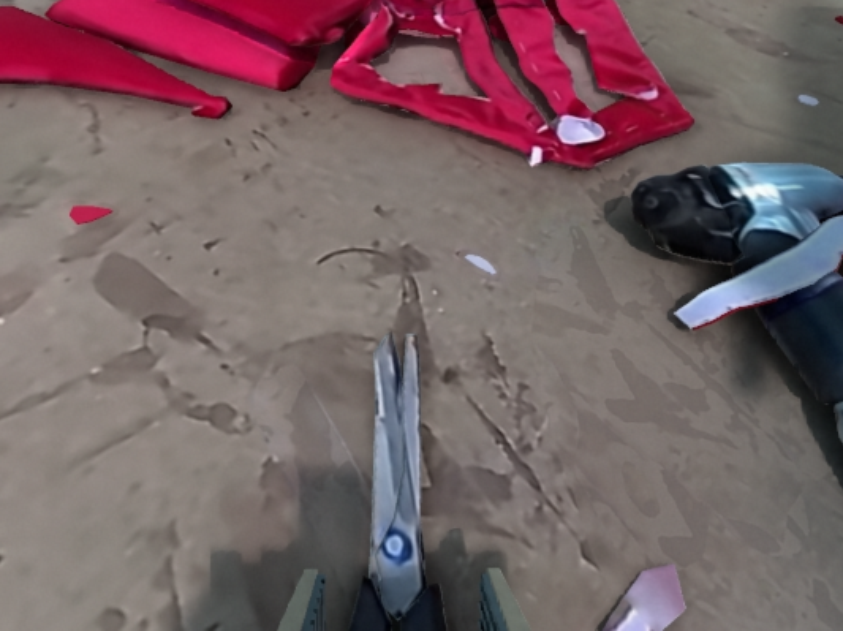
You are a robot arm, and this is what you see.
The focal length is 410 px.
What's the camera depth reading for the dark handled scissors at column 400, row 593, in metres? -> 0.157 m
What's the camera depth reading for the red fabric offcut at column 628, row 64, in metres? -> 0.334 m
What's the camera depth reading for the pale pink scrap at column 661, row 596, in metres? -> 0.159 m
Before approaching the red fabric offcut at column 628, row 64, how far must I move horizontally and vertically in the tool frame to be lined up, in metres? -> Right 0.187 m / up 0.290 m
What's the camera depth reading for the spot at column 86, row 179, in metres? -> 0.274 m
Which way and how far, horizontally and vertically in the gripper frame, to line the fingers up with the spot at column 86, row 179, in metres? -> Left 0.206 m / up 0.179 m
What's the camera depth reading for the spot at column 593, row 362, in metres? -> 0.210 m
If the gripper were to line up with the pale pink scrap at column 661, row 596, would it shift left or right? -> Right
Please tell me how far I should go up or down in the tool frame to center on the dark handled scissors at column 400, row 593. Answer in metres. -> Down 0.013 m
